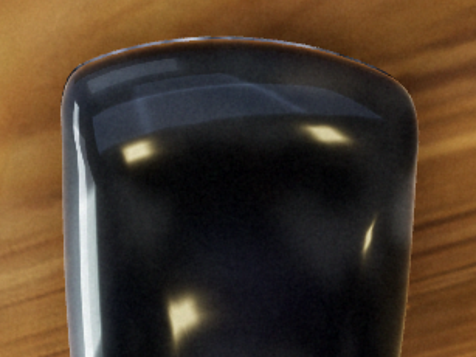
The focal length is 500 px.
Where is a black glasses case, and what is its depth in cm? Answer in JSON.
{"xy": [250, 190], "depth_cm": 7.4}
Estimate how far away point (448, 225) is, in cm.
10.9
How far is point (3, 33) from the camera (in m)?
0.093
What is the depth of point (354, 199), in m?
0.075
